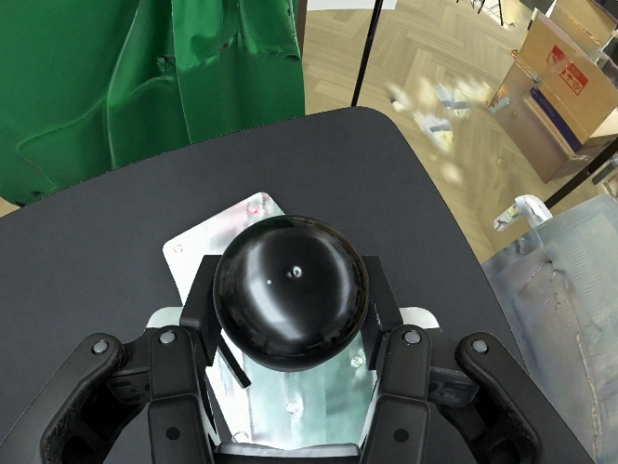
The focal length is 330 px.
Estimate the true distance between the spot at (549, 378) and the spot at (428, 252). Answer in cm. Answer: 42.5
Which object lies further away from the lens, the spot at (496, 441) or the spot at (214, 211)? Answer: spot at (214, 211)
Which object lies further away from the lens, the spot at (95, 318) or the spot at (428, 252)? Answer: spot at (428, 252)
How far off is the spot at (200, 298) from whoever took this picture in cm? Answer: 9.4
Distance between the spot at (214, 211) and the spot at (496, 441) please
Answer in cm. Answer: 33.6
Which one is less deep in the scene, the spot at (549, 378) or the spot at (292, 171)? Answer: spot at (292, 171)
